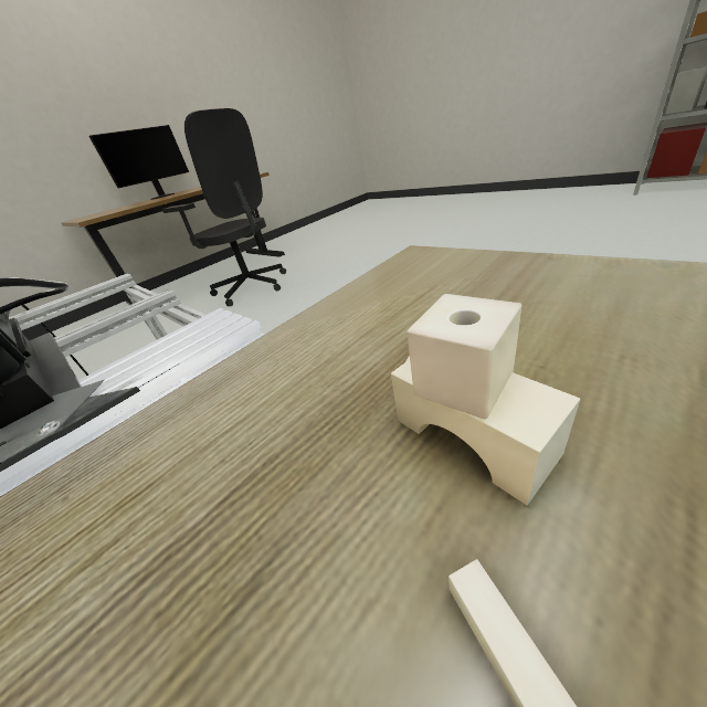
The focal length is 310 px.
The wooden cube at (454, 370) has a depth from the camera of 10.1 centimetres.
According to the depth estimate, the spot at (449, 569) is 9.9 centimetres from the camera.
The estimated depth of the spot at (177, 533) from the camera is 12.7 centimetres.
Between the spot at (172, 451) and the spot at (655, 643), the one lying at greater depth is the spot at (172, 451).
